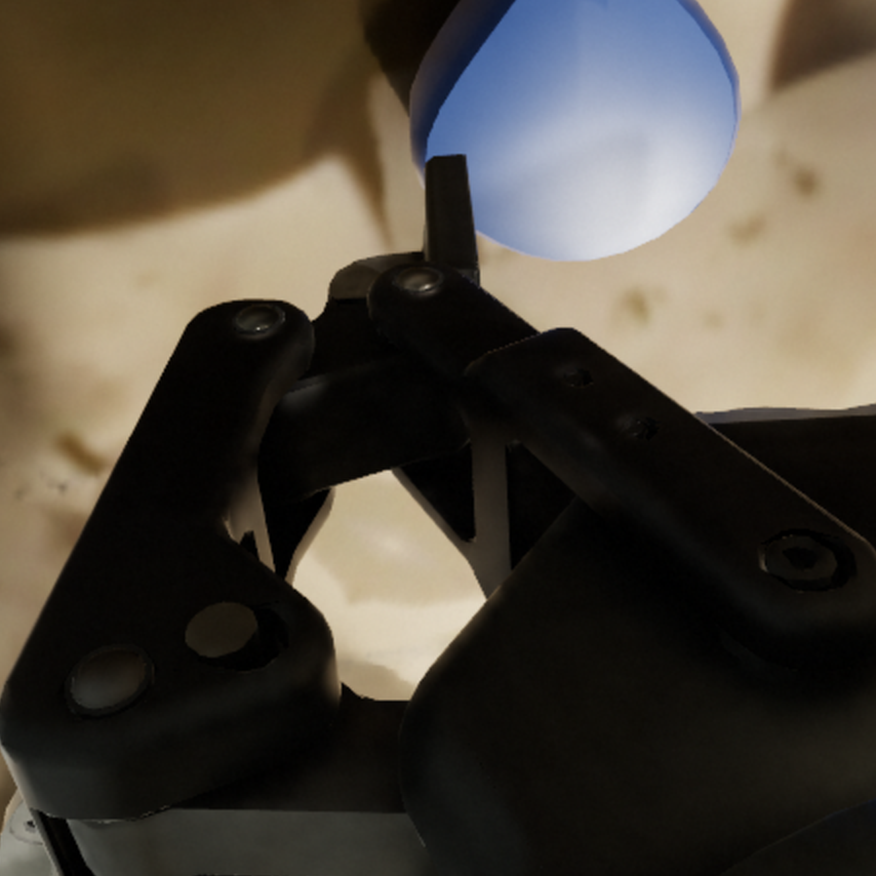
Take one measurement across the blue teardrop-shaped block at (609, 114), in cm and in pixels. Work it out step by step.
Real size ≈ 6.2 cm
Edges: (454, 8), (714, 186)
Size in pixels = √((714 − 454)² + (186 − 8)²) = 315 px
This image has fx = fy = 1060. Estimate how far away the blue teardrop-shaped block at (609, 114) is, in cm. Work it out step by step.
Depth = focal length × real size / size in pixels = 1060 × 6.2 / 315 = 20.9 cm
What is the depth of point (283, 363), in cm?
11.0
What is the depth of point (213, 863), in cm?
7.9
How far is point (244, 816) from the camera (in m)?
0.076
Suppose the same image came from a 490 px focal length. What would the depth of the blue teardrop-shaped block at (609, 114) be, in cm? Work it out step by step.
Depth = focal length × real size / size in pixels = 490 × 6.2 / 315 = 9.6 cm
